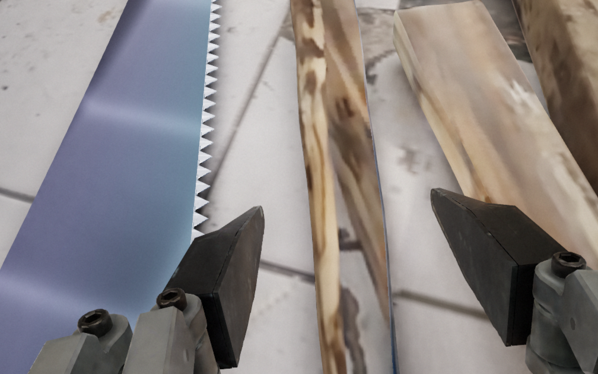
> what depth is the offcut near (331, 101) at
Around 16.2 cm
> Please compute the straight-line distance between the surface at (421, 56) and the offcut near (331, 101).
Around 4.5 cm
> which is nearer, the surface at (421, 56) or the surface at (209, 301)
The surface at (209, 301)
